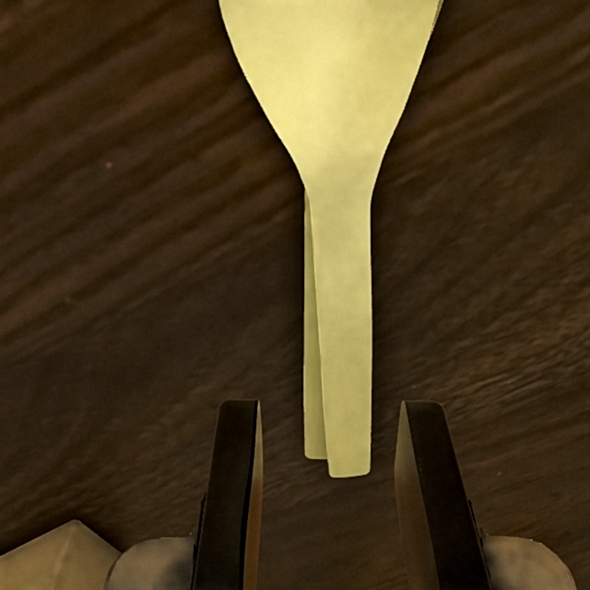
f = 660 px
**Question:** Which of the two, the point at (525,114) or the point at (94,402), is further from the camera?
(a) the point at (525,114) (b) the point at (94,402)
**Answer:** b

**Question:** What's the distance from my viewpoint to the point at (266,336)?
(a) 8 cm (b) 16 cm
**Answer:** b

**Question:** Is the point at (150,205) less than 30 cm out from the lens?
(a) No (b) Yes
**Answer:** b

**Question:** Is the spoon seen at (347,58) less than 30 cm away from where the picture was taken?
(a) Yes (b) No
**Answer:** a

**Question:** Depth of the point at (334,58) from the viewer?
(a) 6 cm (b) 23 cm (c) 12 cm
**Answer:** c

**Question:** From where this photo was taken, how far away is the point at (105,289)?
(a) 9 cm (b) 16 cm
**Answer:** b

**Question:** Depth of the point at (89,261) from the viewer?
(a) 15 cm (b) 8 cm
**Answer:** a

